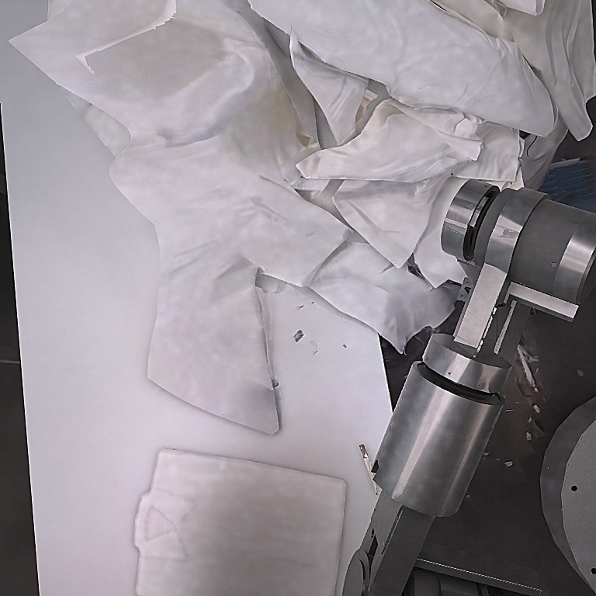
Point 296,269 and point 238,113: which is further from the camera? point 296,269
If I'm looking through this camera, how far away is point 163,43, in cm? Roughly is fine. 71
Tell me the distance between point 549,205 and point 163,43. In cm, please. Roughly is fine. 51
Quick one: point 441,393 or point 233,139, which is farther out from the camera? point 233,139
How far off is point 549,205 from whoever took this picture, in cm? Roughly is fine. 39
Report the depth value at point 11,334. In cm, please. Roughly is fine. 184
